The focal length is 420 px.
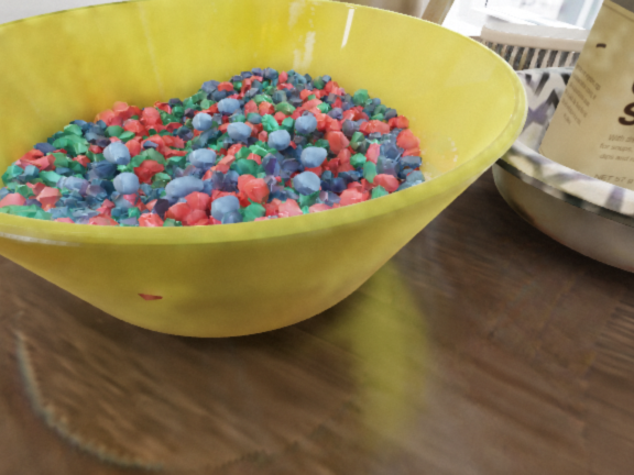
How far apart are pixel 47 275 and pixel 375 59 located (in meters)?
0.151

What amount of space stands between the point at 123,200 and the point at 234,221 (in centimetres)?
3.8

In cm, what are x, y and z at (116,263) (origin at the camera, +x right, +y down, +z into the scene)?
(-3.3, 0.4, 6.5)

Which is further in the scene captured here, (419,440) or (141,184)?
(141,184)

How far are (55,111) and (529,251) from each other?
0.630ft

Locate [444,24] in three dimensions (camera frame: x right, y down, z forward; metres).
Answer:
(0.378, -0.640, 1.286)

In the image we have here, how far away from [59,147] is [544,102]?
22.3 centimetres

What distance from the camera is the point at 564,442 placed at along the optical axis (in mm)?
110

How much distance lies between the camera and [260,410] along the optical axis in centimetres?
11.0

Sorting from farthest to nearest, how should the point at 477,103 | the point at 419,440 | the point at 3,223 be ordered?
the point at 477,103, the point at 419,440, the point at 3,223

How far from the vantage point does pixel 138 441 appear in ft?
0.332

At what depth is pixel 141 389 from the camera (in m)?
0.112

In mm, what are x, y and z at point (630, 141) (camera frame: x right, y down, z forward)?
(119, -37, 169)

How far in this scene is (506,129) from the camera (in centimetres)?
9.2

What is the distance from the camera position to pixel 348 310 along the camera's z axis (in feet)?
0.456

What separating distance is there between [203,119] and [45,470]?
120 mm

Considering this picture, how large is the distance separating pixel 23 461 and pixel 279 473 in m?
0.062

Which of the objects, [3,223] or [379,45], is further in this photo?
[379,45]

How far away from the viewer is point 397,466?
0.102m

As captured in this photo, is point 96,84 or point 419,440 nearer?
point 419,440

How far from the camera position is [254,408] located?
4.35 inches

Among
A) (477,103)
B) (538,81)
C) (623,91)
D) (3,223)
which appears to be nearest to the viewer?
(3,223)

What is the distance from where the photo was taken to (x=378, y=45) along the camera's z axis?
0.584ft
